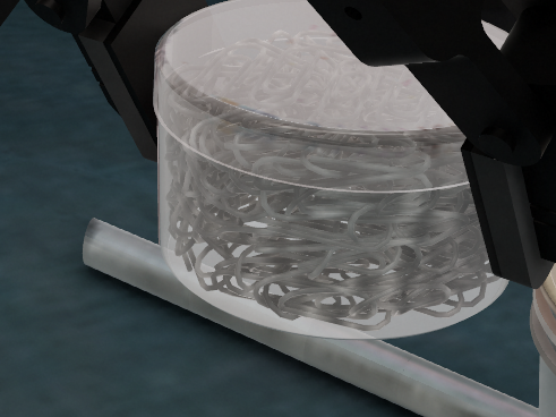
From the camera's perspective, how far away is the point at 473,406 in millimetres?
422

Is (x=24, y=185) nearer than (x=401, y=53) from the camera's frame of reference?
No

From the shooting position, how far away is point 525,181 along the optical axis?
0.251 meters

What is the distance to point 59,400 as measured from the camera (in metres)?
0.435

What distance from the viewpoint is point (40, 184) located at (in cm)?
53.5

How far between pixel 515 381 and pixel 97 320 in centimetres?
11.2

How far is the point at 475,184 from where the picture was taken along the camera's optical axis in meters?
0.250

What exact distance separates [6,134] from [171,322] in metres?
0.124

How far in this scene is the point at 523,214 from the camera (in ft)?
0.836

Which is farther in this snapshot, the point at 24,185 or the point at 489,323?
the point at 24,185

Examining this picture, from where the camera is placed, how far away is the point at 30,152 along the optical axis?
21.79 inches

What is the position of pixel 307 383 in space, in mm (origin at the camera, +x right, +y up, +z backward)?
(7, -45, -448)

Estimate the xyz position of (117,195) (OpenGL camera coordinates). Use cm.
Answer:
(-4.9, 0.4, -53.1)

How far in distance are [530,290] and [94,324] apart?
0.124 metres

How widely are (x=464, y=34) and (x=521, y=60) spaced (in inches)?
0.59

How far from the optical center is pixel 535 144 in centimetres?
23.1
